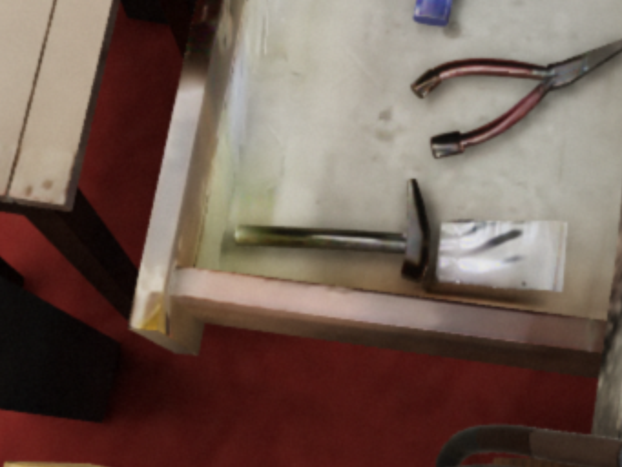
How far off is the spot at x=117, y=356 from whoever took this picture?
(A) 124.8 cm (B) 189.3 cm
A

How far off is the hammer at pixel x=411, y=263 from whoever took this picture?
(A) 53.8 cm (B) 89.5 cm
A

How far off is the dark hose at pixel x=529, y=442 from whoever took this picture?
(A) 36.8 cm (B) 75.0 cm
A

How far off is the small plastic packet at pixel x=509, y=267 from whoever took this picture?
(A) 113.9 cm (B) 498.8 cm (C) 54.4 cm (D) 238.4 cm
C

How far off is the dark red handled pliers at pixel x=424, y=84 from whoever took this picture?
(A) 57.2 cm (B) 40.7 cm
A

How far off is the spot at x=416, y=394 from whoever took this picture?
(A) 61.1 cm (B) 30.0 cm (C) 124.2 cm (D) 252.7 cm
C

